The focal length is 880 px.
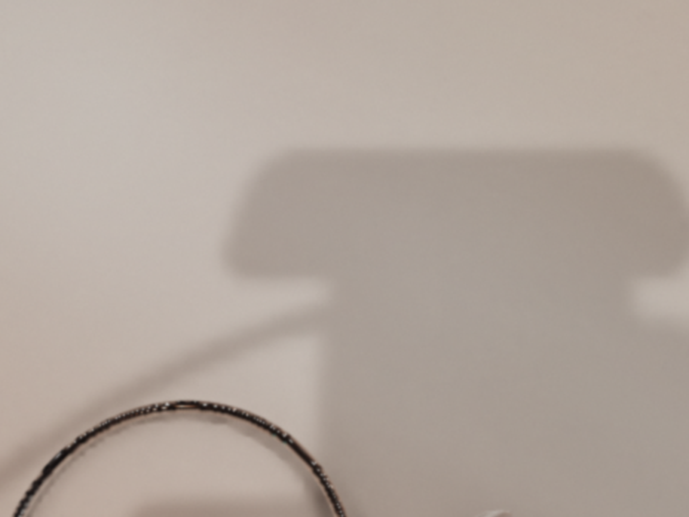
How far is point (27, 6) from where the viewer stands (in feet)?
0.597

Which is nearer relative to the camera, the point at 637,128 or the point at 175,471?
the point at 175,471

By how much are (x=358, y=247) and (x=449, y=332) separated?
2.2 centimetres

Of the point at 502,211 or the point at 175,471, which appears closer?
the point at 175,471

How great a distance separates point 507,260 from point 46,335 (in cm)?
8.1

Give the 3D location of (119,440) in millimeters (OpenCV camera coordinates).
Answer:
(-36, 29, 138)

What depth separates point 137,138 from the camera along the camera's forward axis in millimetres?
167

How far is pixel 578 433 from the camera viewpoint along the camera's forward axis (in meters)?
0.143

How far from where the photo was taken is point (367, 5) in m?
0.186

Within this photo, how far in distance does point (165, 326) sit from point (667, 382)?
3.32 inches

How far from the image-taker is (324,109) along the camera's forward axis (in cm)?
17.2

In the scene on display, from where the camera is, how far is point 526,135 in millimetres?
171

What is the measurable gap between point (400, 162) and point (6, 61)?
3.22 inches

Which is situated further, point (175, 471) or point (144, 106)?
point (144, 106)

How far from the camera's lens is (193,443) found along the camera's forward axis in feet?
0.455

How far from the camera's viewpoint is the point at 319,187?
0.163m

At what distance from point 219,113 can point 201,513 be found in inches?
3.04

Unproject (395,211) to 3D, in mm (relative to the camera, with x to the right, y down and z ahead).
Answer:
(9, -8, 161)

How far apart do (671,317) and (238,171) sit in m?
0.081

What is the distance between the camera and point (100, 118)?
169 millimetres

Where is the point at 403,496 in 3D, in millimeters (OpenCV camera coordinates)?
(9, 37, 136)
